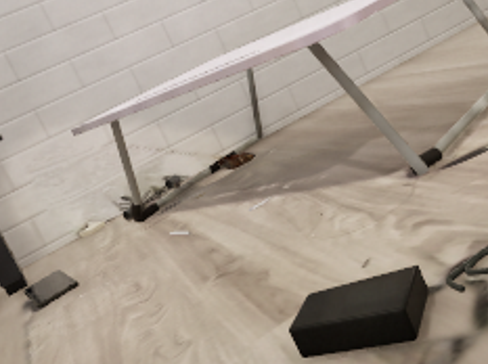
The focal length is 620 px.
From the look of it, the charger @ (365, 321) is 19.4 inches from the camera.
The physical length of the charger @ (365, 321) comes to roughly 4.7 inches.
Relative to the camera, the white folding table @ (181, 86) sits at a depth of 36.4 inches.
The white folding table @ (181, 86) lies at a distance from the charger @ (365, 321) of about 20.8 inches.
